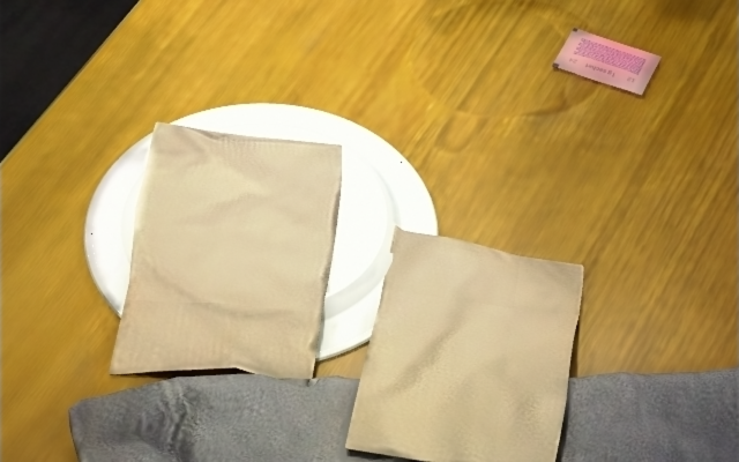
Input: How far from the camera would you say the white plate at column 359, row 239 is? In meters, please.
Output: about 1.25 m
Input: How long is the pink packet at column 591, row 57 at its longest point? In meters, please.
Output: about 0.05 m
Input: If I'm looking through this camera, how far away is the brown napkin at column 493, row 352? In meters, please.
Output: about 1.20 m
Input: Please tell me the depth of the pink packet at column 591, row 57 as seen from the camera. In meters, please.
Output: about 1.36 m
